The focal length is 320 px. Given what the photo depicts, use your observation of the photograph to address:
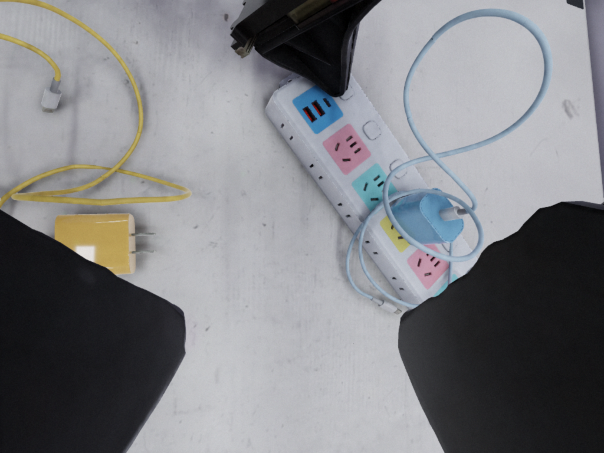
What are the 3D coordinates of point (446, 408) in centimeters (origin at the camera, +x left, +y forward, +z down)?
(-2.9, 6.3, 3.6)

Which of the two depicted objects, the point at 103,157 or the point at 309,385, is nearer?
the point at 103,157

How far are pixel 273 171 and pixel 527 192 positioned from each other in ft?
1.01

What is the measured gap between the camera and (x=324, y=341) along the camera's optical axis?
284 mm

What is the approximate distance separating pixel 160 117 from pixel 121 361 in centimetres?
24.1

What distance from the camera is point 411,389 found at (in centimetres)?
30.7

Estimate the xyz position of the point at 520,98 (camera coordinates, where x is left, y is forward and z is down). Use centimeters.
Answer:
(-26.9, 39.5, -15.7)

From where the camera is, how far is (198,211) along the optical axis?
0.26 meters

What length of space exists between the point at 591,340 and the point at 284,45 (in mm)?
249

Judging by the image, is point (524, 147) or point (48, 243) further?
point (524, 147)

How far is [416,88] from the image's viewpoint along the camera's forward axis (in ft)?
1.13

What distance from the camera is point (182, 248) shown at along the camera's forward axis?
0.834 ft

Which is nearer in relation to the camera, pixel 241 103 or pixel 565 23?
pixel 241 103

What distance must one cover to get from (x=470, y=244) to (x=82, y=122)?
37.7 centimetres

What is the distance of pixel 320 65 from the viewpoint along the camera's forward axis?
0.24 meters

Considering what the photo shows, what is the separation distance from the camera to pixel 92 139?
24.2cm

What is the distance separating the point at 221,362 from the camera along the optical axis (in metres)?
0.26
